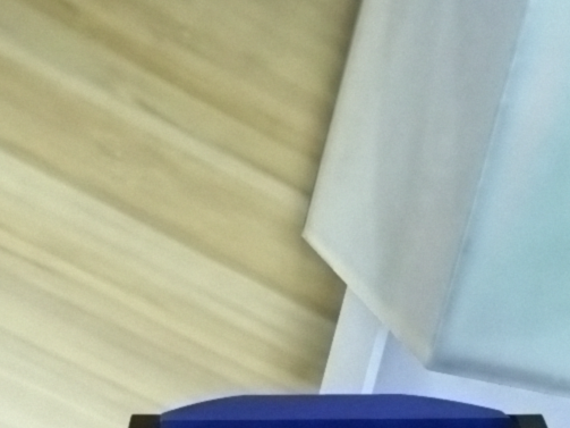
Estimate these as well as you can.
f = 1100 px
distance camera point 70,307
Measure in mm. Return JSON.
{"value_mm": 387}

please estimate depth for point 470,156
Measure in mm. Return JSON.
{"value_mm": 242}

Find the depth of point 432,295. Measure in mm. Return JSON.
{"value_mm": 246}

Work out how far point 198,58 is from the camera's viewpoint. Measure in mm. Return JSON.
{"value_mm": 380}

How far is point 470,156 away from point 198,318, in mm? Return JSON.
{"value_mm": 177}

i need the depth for point 83,202
Measure in mm. Return JSON.
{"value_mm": 382}

